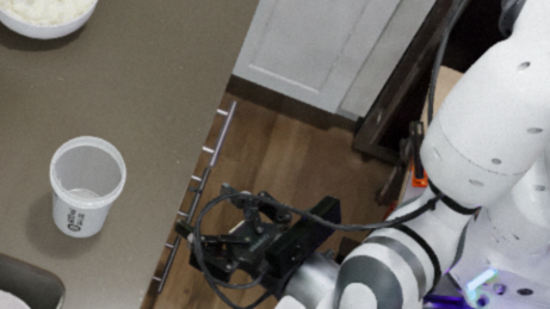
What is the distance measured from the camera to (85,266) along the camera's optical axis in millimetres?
1412

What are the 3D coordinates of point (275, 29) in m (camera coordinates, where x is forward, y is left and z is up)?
(2.404, 0.000, 0.280)

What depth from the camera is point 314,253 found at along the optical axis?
4.443 feet

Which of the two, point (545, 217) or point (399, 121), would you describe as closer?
point (545, 217)

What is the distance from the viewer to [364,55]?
7.815 feet

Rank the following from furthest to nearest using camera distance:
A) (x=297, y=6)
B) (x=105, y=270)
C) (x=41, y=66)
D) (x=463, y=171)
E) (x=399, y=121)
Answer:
(x=399, y=121), (x=297, y=6), (x=41, y=66), (x=105, y=270), (x=463, y=171)

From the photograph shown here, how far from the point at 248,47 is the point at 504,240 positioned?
109.9cm

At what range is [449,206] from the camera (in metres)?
1.262

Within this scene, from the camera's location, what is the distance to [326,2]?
2.284 metres

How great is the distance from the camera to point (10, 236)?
1.406 m

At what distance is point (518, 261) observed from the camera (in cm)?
153.8

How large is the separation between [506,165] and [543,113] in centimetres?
6.8

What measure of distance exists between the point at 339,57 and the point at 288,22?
0.144 metres

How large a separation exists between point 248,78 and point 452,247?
52.30 inches

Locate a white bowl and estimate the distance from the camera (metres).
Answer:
[43, 32], 1.503 metres

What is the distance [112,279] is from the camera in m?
1.413

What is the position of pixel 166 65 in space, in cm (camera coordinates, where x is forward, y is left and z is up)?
(159.2, 16.1, 13.3)

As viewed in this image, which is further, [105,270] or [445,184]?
[105,270]
